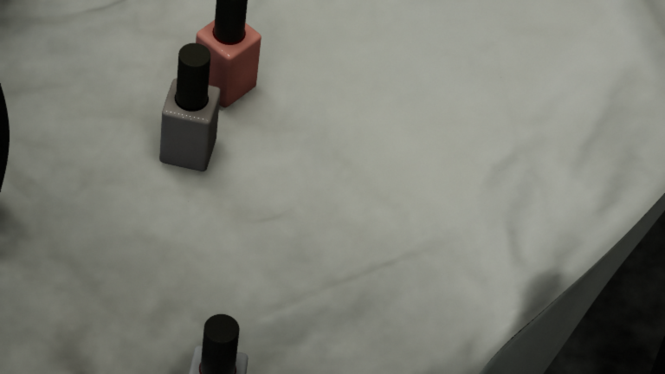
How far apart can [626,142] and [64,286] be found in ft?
1.082

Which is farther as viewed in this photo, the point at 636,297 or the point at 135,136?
the point at 636,297

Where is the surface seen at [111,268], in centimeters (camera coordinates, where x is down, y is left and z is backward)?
(4.3, 11.7, -113.5)

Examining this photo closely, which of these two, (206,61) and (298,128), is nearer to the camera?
(206,61)

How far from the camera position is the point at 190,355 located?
43.52 inches

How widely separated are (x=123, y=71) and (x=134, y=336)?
18.2 centimetres

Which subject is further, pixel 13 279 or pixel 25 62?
pixel 25 62

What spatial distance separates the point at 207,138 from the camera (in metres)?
1.159

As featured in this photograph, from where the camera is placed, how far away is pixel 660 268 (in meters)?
2.177

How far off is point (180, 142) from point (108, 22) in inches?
4.49

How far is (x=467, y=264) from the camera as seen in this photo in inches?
45.64

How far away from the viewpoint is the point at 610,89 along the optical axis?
4.093ft

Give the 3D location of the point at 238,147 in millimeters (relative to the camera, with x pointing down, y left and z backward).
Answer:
(-22, 52, -1195)

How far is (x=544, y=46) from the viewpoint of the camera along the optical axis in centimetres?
126.4

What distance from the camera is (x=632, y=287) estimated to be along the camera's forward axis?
85.02 inches

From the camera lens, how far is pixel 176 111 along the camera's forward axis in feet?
3.774

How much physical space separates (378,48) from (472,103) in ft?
0.214
